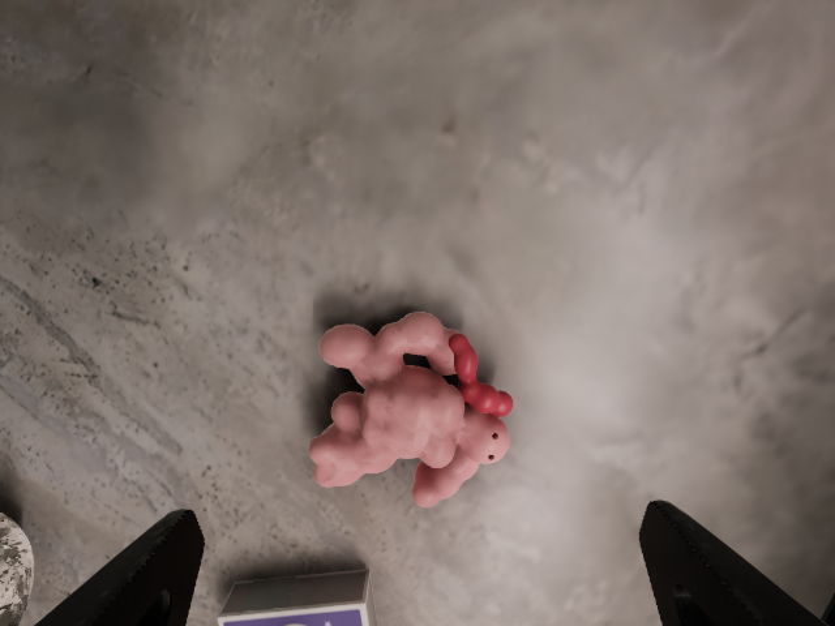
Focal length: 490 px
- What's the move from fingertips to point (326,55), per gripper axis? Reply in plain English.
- Move the gripper 1.2 inches to the left, 3.1 inches up and 4.6 inches forward.
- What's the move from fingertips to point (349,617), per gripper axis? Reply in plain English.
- Move the gripper 1.0 inches to the left, 4.0 inches down and 1.4 inches forward.
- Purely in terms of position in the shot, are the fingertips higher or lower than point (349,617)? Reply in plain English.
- In the shot, the fingertips appear higher than point (349,617).
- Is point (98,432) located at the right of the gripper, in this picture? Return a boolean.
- false
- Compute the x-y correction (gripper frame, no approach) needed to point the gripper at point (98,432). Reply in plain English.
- The sideways and vertical offset from the gripper's axis to point (98,432) is 4.7 inches to the left and 1.8 inches down.
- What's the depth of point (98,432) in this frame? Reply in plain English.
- I'd say 7.2 inches.
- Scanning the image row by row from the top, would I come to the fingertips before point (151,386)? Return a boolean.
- False.
